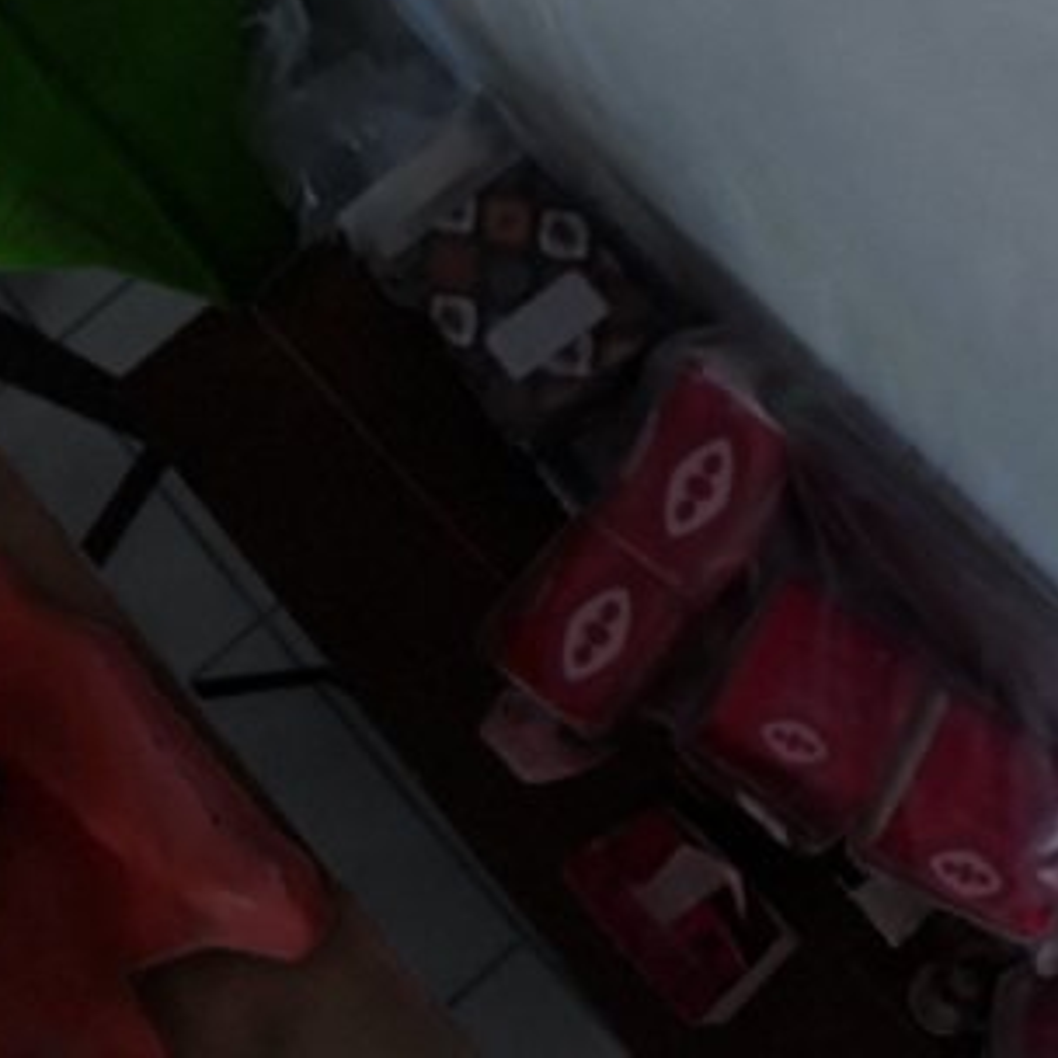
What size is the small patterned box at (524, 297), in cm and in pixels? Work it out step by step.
Physical size ≈ 11.9 cm
Opposite edges: (449, 353), (602, 240)
Apparent size = √((602 − 449)² + (353 − 240)²) = 190 px
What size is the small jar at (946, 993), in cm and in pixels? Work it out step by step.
Physical size ≈ 4.0 cm
Opposite edges: (946, 960), (946, 1033)
Apparent size = 1033 − 960 = 73 px
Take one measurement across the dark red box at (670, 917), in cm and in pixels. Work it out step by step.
Physical size ≈ 7.2 cm
Opposite edges: (630, 954), (730, 864)
Apparent size = √((730 − 630)² + (954 − 864)²) = 135 px
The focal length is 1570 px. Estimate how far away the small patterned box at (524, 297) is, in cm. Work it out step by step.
Depth = focal length × physical size ÷ apparent size = 1570 × 11.9 ÷ 190 = 98.3 cm
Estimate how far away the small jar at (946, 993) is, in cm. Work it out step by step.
Depth = focal length × physical size ÷ apparent size = 1570 × 4.0 ÷ 73 = 86.0 cm
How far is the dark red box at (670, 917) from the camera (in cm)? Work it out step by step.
Depth = focal length × physical size ÷ apparent size = 1570 × 7.2 ÷ 135 = 83.7 cm
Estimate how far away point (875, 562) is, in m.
0.832
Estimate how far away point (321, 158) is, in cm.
109.1
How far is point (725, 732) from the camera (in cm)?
85.2
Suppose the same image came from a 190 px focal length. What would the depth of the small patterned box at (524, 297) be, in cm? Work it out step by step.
Depth = focal length × physical size ÷ apparent size = 190 × 11.9 ÷ 190 = 11.9 cm
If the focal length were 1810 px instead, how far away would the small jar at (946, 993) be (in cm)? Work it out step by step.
Depth = focal length × physical size ÷ apparent size = 1810 × 4.0 ÷ 73 = 99.2 cm
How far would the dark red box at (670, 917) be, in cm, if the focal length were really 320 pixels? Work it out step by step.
Depth = focal length × physical size ÷ apparent size = 320 × 7.2 ÷ 135 = 17.1 cm
